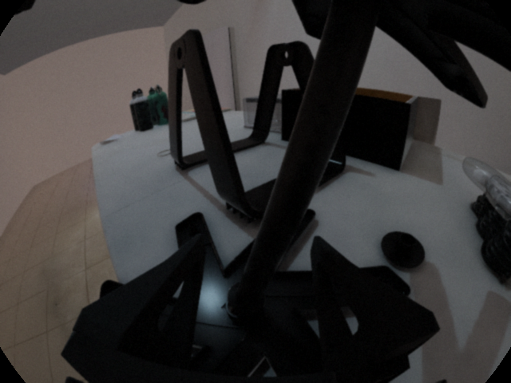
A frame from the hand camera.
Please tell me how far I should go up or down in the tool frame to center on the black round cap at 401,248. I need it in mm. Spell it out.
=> Down forty-three millimetres
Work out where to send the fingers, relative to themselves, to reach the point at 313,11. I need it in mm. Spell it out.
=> Right thirty-six millimetres, then up one hundred thirty-six millimetres, then forward sixty-four millimetres
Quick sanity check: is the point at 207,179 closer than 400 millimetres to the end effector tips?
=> Yes
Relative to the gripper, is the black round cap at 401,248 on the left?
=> No
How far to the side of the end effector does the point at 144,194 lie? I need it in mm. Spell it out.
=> Left one hundred eighty-eight millimetres
